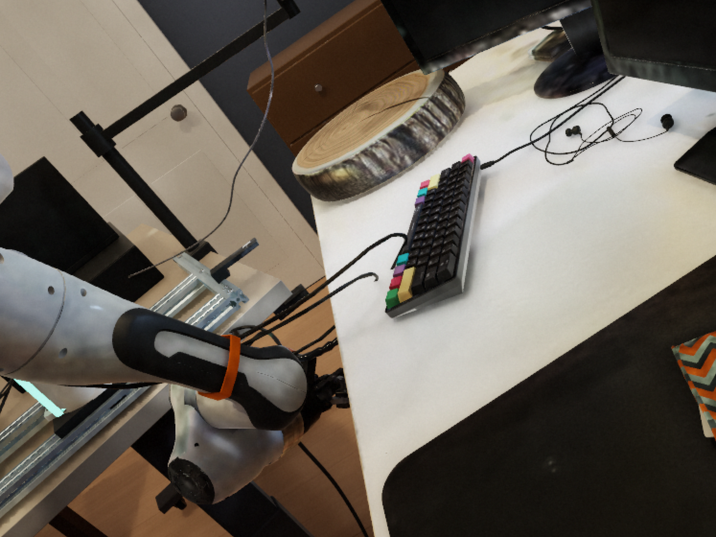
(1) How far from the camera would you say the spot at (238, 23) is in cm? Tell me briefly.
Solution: About 242 cm from the camera.
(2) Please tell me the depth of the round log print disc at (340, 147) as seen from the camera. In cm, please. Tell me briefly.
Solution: Close to 115 cm.
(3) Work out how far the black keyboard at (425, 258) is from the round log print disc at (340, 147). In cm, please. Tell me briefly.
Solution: About 47 cm.
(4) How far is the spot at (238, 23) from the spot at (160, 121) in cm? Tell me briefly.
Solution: Just about 49 cm.
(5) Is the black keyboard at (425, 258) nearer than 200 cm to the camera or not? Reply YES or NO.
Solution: YES
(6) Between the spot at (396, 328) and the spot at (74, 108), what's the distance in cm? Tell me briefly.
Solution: Best guess: 217 cm.
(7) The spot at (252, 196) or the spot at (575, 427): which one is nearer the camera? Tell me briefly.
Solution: The spot at (575, 427), I think.
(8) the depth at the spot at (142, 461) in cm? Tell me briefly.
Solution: Around 253 cm.
